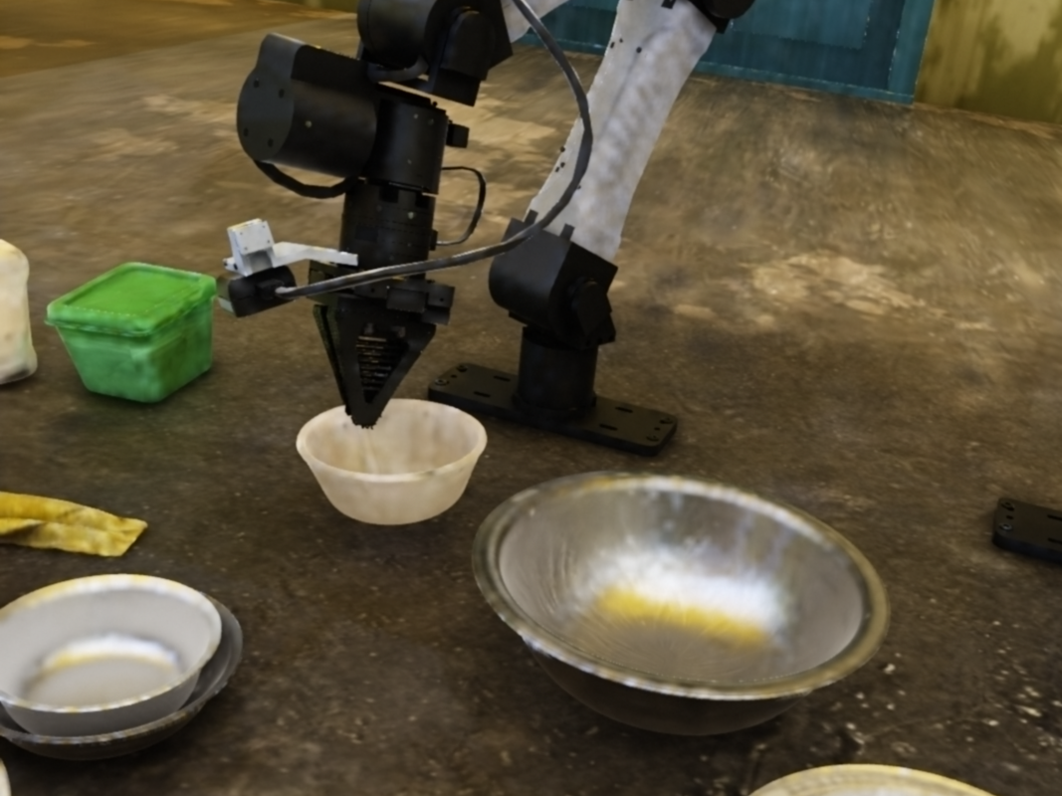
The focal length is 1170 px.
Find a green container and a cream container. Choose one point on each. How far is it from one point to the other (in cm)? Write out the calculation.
Green container: pixel (110, 364), depth: about 86.6 cm
Cream container: pixel (412, 452), depth: about 78.2 cm
Gap across the image: about 24.8 cm
Depth gap = 86.6 - 78.2 = 8.4 cm
Total distance = sqrt(gap across the image^2 + depth gap^2) = sqrt(24.8^2 + 8.4^2) = 26.2 cm
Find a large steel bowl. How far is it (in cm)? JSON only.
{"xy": [667, 649], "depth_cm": 67.9}
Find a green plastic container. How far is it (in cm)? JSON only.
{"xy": [128, 289], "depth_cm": 89.8}
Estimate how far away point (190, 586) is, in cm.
67.7
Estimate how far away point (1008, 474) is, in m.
0.97
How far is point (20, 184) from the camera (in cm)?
134.6
